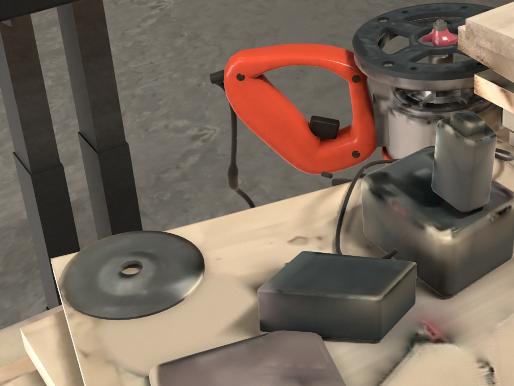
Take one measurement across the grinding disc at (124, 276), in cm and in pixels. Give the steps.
Actual span ≈ 10.3 cm
Opposite edges: (60, 289), (204, 260)
Apparent span = √((204 − 60)² + (289 − 260)²) = 147 px
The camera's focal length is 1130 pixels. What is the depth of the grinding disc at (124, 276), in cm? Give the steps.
Distance from the camera = focal length × actual span ÷ apparent span = 1130 × 10.3 ÷ 147 = 79.2 cm
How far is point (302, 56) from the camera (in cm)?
106.6
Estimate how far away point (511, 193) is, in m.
0.760
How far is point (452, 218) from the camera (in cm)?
73.9
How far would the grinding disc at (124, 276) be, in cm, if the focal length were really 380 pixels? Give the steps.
Distance from the camera = focal length × actual span ÷ apparent span = 380 × 10.3 ÷ 147 = 26.6 cm
